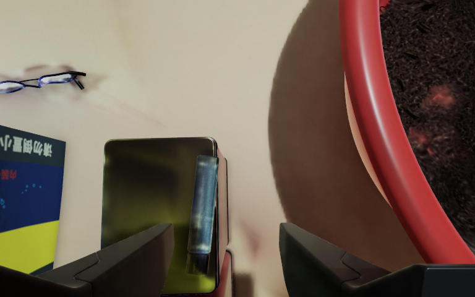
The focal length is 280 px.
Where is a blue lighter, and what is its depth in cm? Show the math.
Location: (203, 233)
Edge pixels: (196, 275), (208, 155)
Apparent size = √((208 − 196)² + (275 − 155)²) = 121 px
Physical size ≈ 8.9 cm
Depth = focal length × physical size / apparent size = 280 × 8.9 / 121 = 20.6 cm
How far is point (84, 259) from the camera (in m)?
0.069
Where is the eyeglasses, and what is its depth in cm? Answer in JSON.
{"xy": [55, 79], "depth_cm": 41.1}
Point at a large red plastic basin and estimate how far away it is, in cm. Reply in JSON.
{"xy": [385, 146], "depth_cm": 19.2}
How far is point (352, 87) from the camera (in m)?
0.206
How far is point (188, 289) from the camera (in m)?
0.217
